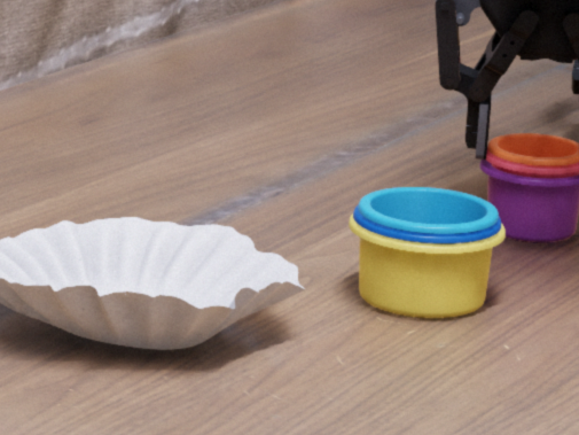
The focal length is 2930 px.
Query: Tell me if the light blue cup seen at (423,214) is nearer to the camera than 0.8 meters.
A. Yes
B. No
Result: B.
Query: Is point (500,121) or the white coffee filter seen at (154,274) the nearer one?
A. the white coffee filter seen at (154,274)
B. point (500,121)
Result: A.
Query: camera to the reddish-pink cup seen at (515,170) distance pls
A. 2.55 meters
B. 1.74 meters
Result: B.
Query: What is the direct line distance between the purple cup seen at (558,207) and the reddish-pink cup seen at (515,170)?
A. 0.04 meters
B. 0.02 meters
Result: A.
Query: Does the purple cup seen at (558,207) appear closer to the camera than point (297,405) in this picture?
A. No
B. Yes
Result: A.
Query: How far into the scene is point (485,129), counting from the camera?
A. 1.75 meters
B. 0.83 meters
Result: A.
